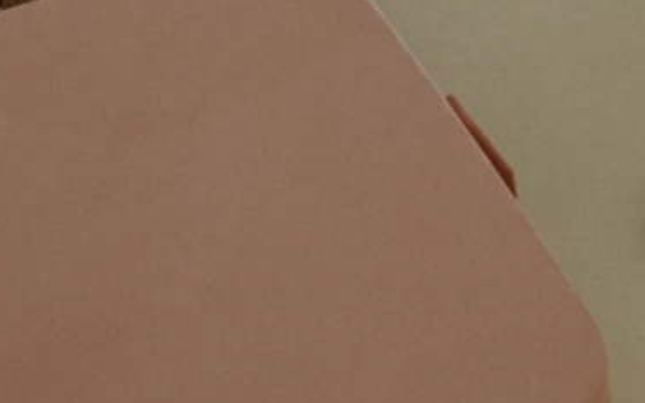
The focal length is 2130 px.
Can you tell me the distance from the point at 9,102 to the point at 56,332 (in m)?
0.07

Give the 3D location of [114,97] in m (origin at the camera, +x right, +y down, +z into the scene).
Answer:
(-0.037, -0.019, 0.383)

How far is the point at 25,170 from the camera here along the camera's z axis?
371mm

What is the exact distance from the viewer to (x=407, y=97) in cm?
36.8

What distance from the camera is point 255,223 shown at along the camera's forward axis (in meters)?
0.35

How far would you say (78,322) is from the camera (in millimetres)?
337

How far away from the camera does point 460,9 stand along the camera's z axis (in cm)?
47.6

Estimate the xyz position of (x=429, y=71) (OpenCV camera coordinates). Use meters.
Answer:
(0.023, -0.028, 0.461)

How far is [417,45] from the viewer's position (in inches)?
18.45

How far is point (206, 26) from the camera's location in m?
0.40

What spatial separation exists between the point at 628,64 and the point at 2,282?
0.16 m

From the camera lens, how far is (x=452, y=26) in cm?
47.2

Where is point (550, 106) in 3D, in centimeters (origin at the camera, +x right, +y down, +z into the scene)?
(4.8, -2.0, 44.4)

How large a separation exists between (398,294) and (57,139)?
3.08 inches

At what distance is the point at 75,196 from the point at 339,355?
6.5cm

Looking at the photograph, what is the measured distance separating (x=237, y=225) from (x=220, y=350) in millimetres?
29

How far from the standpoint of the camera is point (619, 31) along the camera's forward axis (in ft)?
1.51
